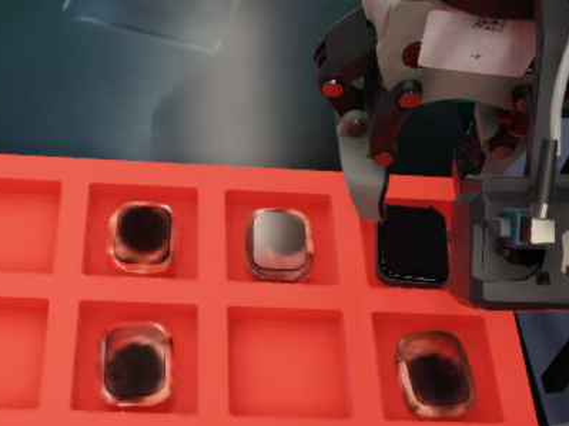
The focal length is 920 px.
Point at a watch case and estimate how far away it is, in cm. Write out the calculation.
Position in the image: (431, 378)
Edge pixels: (424, 332), (445, 418)
Size in the image = sqrt((445 - 424)**2 + (418 - 332)**2) = 89 px
Actual size ~ 4.0 cm
Depth = focal length * actual size / size in the image = 920 * 4.0 / 89 = 41.3 cm
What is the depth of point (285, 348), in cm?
40.8
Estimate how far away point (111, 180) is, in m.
0.437
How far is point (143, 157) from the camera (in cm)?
47.7
